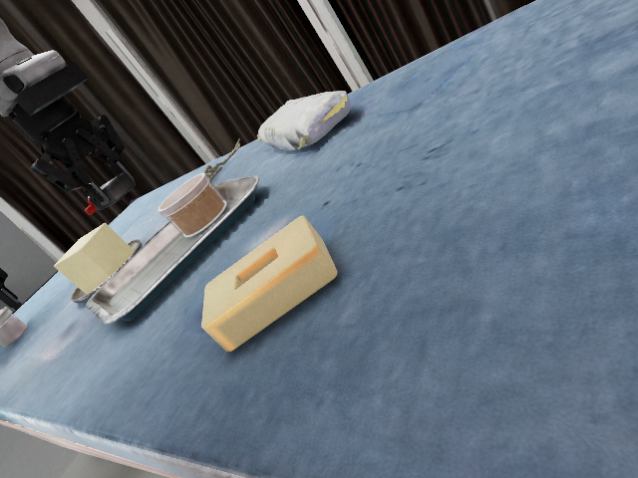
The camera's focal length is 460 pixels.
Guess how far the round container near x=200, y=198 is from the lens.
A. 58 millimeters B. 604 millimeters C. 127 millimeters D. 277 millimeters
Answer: B. 604 millimeters
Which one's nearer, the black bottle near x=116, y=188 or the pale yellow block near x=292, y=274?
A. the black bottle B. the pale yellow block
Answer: B. the pale yellow block
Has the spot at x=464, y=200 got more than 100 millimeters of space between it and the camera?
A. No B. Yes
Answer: B. Yes
